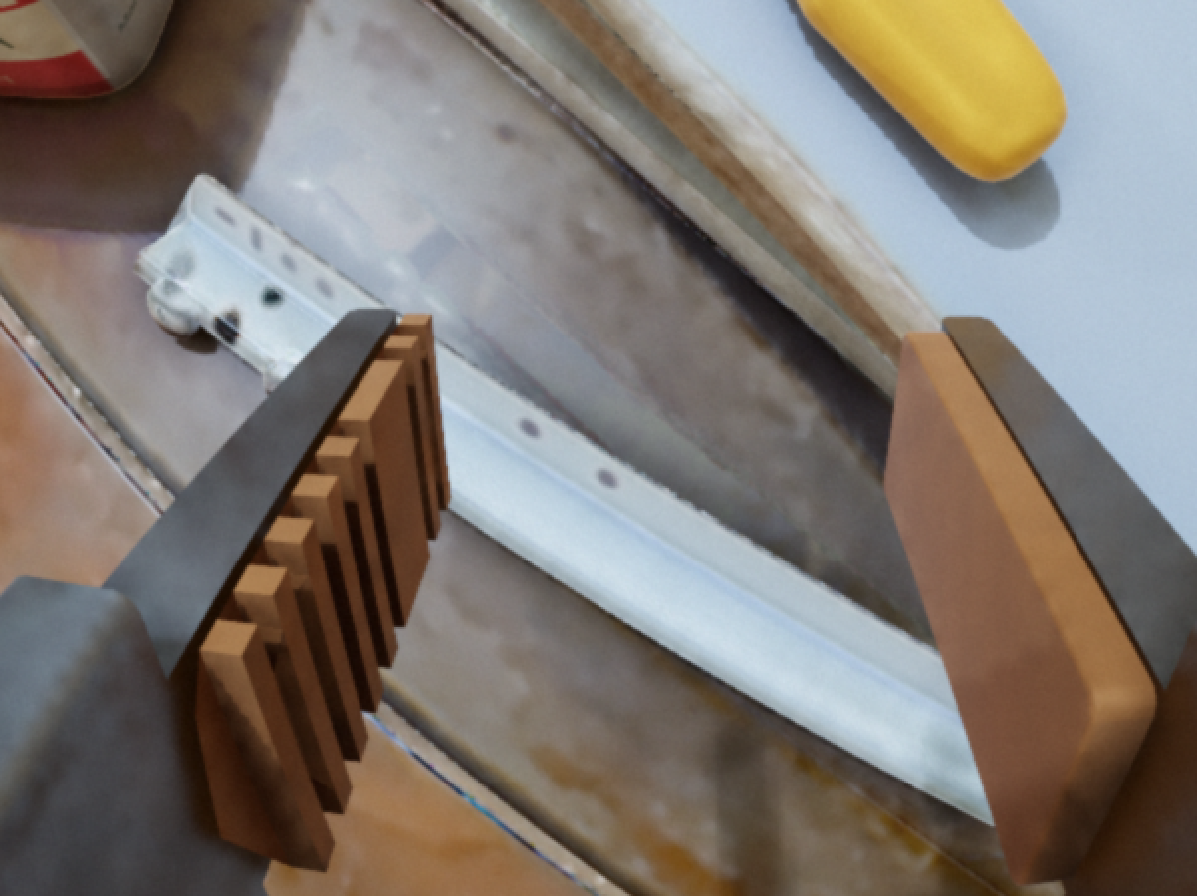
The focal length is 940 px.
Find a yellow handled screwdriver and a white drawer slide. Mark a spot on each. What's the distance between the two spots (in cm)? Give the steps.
Yellow handled screwdriver: pixel (937, 22), depth ≈ 11.8 cm
White drawer slide: pixel (688, 582), depth ≈ 19.0 cm
Difference across the image ≈ 10.1 cm
Depth difference = 19.0 − 11.8 = 7.2 cm
Total distance = √(difference across the image² + depth difference²) = √(10.1² + 7.2²) = 12.4 cm
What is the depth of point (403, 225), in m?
0.208
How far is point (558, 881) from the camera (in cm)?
17.3
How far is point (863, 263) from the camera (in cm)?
13.9
